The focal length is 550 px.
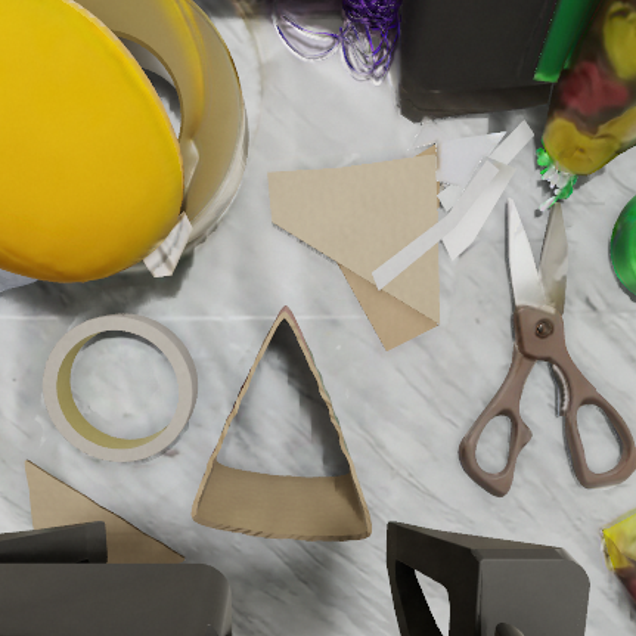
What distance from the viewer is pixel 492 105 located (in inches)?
14.08

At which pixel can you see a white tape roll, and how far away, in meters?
[71,431], 0.339 meters

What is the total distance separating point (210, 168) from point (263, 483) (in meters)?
0.196

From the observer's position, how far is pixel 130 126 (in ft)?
0.841

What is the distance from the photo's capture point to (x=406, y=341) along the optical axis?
368mm

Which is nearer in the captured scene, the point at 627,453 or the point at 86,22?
the point at 86,22

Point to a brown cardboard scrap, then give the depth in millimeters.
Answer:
[362,204], 358 millimeters

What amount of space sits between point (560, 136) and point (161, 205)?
23.8 centimetres

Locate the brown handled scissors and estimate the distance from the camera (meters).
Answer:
(540, 344), 0.367 meters

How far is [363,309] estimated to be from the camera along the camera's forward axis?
365 millimetres

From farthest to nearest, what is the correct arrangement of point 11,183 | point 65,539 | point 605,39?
point 605,39, point 11,183, point 65,539

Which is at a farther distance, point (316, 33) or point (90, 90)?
point (316, 33)

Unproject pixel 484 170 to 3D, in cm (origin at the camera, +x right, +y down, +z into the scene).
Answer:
(10.3, -9.0, 36.1)

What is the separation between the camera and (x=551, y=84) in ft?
1.154

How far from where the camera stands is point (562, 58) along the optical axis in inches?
11.22

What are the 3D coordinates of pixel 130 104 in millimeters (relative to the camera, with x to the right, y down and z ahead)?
(-86, -96, 258)

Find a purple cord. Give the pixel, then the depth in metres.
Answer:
(360, 2), 0.339 metres

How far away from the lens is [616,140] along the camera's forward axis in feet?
1.082

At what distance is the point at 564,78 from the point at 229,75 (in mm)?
179

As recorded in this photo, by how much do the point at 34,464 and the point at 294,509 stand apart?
0.611ft

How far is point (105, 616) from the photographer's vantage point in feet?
0.255
